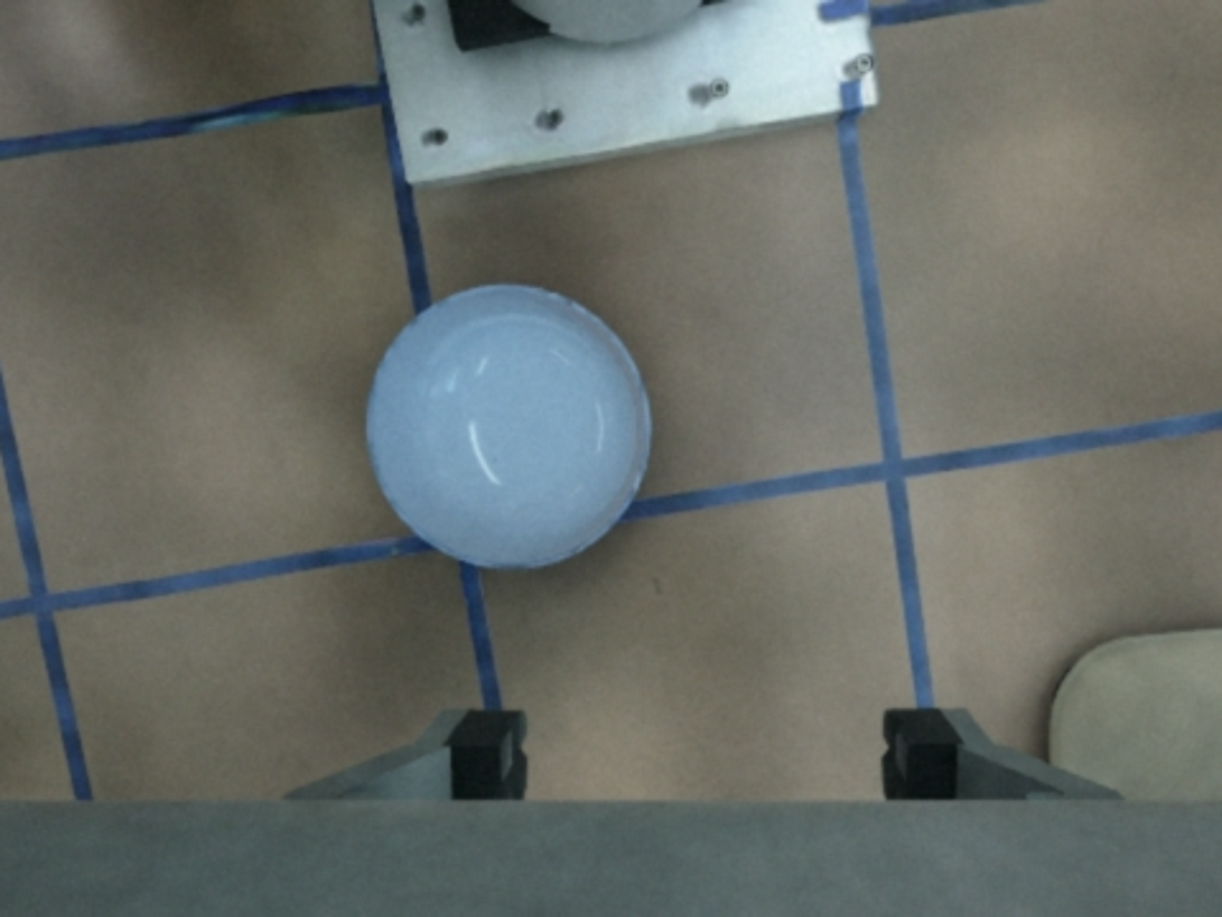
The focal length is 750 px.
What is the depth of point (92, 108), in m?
0.403
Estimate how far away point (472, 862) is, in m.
0.078
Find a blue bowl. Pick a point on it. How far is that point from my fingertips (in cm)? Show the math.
Where the fingertips would meet: at (704, 743), depth ≈ 14.3 cm
Blue bowl: at (456, 439), depth ≈ 40.4 cm
Forward = object depth − fingertip depth = 40.4 − 14.3 = 26.1 cm
Right of the fingertips ≈ -13.5 cm
Down from the fingertips ≈ -6.4 cm
Straight-line distance = √(forward² + right² + down²) = √(26.1² + (-13.5)² + (-6.4)²) = 30.1 cm
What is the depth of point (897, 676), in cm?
42.3
